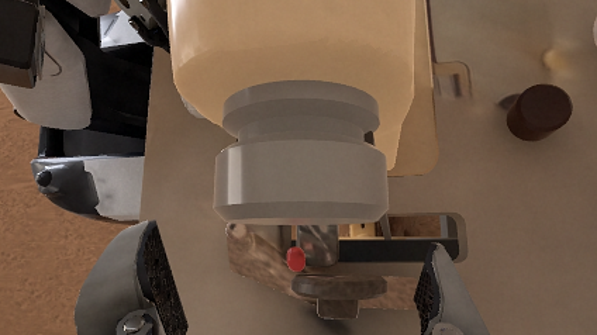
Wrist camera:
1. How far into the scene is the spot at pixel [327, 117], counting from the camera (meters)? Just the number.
0.131
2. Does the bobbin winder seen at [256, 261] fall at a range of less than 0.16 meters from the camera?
No.
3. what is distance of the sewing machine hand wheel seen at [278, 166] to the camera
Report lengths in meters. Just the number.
0.118
